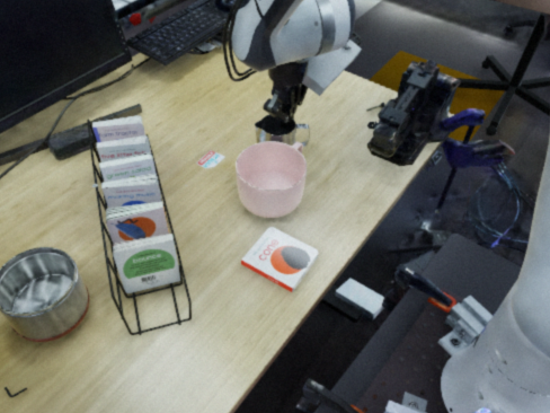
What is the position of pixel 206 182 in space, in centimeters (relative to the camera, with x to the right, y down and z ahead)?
(-13.2, -4.7, 96.5)

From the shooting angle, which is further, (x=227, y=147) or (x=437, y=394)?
(x=227, y=147)

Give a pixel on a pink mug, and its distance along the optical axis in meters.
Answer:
(263, 170), 0.958 meters

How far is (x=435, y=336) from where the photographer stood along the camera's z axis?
796 mm

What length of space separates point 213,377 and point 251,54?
0.450m

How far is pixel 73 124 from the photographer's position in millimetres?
1071

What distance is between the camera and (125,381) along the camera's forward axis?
2.288ft

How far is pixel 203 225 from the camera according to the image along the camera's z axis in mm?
892

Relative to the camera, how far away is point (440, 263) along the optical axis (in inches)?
35.77

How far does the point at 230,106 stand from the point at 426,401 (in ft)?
2.374

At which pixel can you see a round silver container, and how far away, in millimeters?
(34, 277), 771 millimeters

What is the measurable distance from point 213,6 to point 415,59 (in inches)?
66.56

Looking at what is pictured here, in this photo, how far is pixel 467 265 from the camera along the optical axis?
2.971 ft

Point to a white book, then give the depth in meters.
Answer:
(147, 266), 0.760 meters

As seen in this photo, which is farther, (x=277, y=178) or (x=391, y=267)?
(x=391, y=267)

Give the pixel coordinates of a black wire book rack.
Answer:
(116, 277)

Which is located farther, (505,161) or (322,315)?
(505,161)

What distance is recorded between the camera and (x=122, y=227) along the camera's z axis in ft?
2.558

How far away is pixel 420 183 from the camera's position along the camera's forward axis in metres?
2.053

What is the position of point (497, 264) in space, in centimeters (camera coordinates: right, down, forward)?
(40.3, 10.5, 90.7)

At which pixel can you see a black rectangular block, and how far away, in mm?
(73, 135), 1000 mm

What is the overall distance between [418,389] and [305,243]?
291mm
